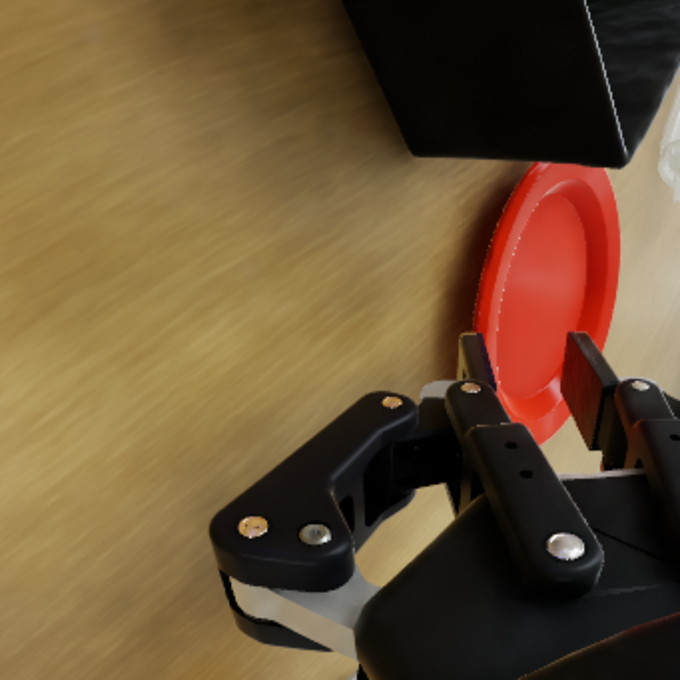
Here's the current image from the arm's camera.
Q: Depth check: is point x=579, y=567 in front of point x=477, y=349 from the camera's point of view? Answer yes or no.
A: Yes.
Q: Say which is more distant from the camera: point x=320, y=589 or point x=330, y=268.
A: Point x=330, y=268.
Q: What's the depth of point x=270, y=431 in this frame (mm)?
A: Around 141 millimeters.
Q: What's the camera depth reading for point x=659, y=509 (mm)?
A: Around 77 millimeters.
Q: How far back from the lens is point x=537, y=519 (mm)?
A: Around 74 millimeters.
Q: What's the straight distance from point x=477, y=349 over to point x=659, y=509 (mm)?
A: Around 79 millimeters.
